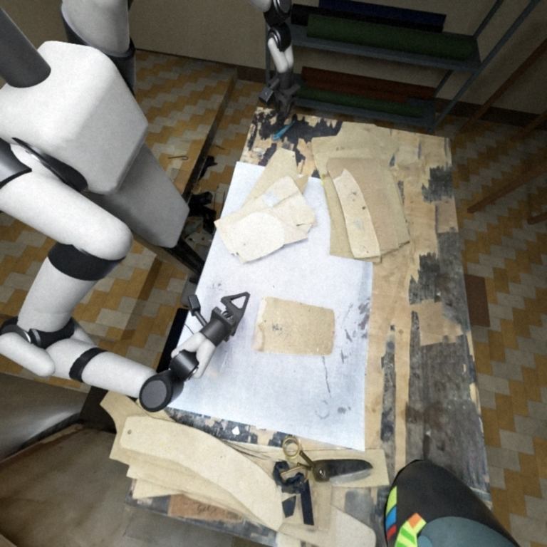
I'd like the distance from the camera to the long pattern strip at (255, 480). 0.466 metres
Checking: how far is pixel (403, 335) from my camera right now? 0.598 metres
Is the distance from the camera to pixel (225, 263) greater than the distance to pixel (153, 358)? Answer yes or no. no
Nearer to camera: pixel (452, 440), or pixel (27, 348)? pixel (27, 348)
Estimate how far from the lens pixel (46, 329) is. 0.364 metres
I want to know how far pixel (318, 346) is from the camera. 0.577 metres
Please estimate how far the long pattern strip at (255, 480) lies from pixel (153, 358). 1.263 metres
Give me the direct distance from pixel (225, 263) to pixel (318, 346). 0.411 metres
